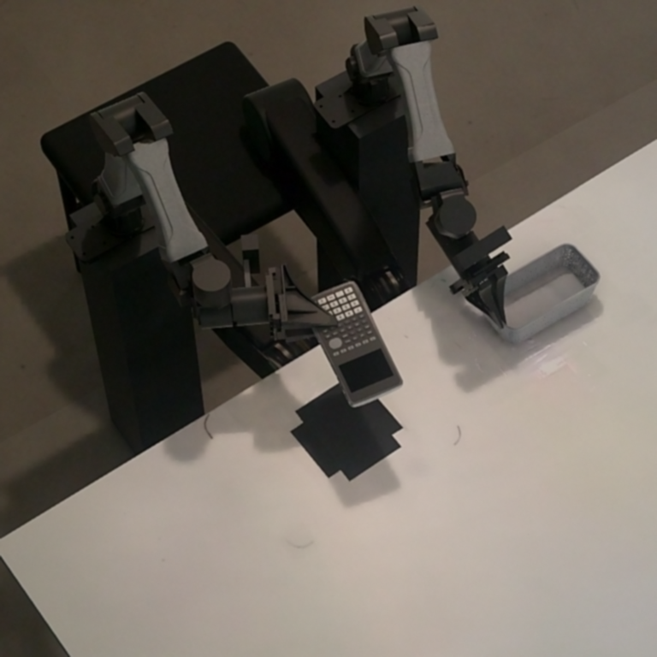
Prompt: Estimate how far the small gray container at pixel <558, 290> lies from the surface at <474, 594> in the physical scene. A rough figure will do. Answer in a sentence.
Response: From the surface at <474, 594> to the small gray container at pixel <558, 290> it is 56 centimeters.

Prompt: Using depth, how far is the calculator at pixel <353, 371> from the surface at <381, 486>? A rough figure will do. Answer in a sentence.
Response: The segment joining the calculator at pixel <353, 371> and the surface at <381, 486> has a length of 21 centimeters.

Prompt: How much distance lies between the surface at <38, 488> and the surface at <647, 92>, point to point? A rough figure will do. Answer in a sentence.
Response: The vector from the surface at <38, 488> to the surface at <647, 92> has a length of 160 centimeters.

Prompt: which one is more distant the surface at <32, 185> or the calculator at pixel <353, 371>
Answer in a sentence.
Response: Ranking the surface at <32, 185> and the calculator at pixel <353, 371> by depth, the farther comes out as the surface at <32, 185>.

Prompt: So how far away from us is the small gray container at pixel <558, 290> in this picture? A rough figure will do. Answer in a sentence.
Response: The camera sees the small gray container at pixel <558, 290> at a depth of 333 centimeters.

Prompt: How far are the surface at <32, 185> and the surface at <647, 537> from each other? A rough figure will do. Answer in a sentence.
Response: The straight-line distance between the surface at <32, 185> and the surface at <647, 537> is 182 centimeters.

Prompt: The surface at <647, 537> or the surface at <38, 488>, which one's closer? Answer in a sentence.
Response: In the depth comparison of the surface at <38, 488> and the surface at <647, 537>, the closer one is the surface at <647, 537>.

